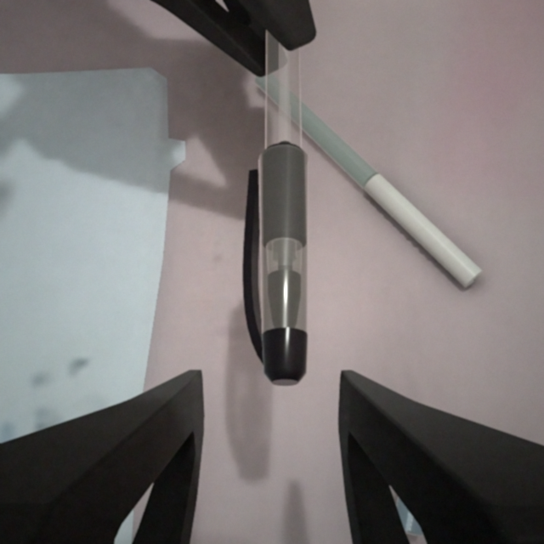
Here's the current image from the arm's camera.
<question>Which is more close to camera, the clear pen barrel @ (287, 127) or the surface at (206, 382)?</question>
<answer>clear pen barrel @ (287, 127)</answer>
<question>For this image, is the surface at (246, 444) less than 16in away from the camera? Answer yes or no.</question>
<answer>Yes</answer>
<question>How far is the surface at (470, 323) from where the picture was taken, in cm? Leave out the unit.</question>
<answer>20.8</answer>
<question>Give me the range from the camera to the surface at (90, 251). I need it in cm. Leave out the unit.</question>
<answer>21.8</answer>
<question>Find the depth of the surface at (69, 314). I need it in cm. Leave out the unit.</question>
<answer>20.7</answer>
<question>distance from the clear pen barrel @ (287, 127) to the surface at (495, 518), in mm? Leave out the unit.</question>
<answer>118</answer>
